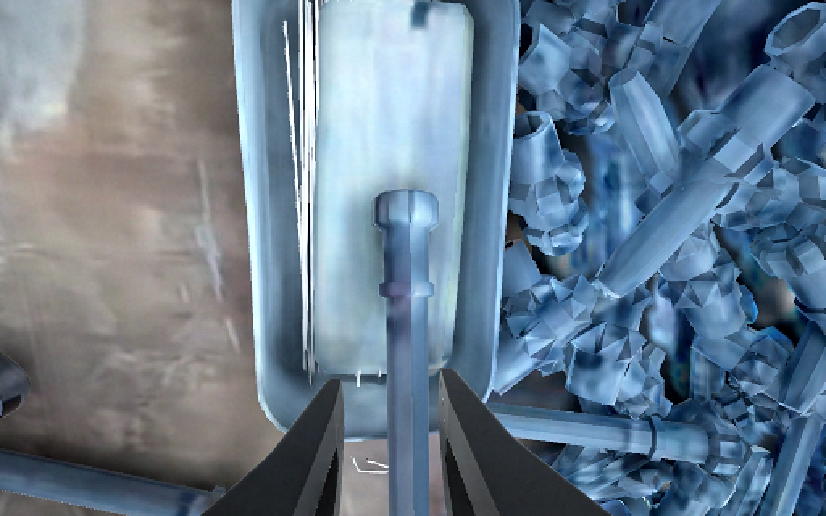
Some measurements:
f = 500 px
To point straight at point (341, 174), the robot's hand shifts in its camera picture up.
Measured from the fingertips in the gripper frame, point (820, 47) lies 9.7 cm right, 7.0 cm up and 3.1 cm forward.
The blue-grey stem seen at (405, 386) lies ahead of the gripper tips, along the gripper axis, by 0.8 cm.
The distance between the camera and point (800, 2) comes out to 15.4 cm.
In the pointing direction, the distance still to close between the jaws and point (341, 174) is 4.5 cm.
You point straight at point (800, 2) after moving 12.7 cm right and 7.7 cm up.
